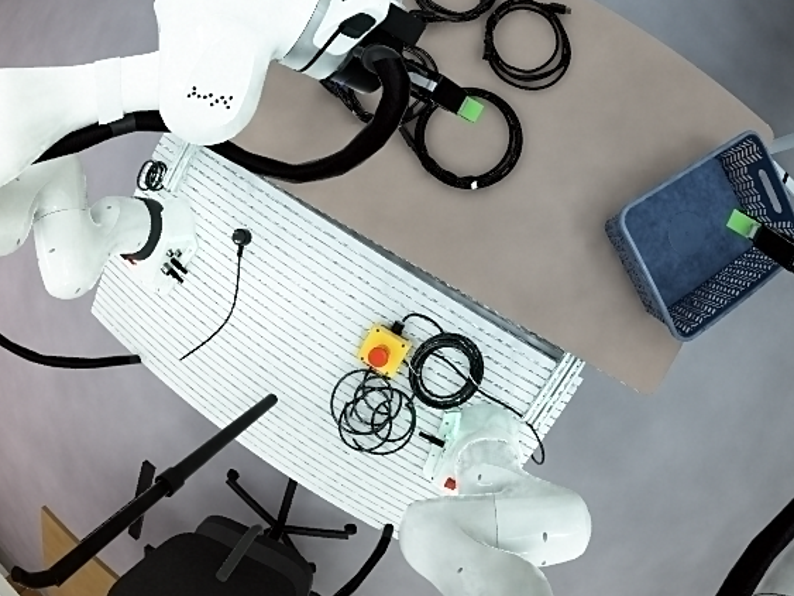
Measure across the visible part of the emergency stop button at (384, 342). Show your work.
Real span: about 8.0 cm
Endpoints: (368, 333), (405, 355)
Span in the image = sqrt((405 - 368)^2 + (355 - 333)^2) = 43 px
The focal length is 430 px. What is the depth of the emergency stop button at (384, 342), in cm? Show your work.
Distance = focal length * real span / span in the image = 430 * 8.0 / 43 = 80.0 cm
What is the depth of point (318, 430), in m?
0.839
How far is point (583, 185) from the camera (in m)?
0.685
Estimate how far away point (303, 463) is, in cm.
84.3
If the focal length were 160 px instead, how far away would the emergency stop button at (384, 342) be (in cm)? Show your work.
Distance = focal length * real span / span in the image = 160 * 8.0 / 43 = 29.8 cm
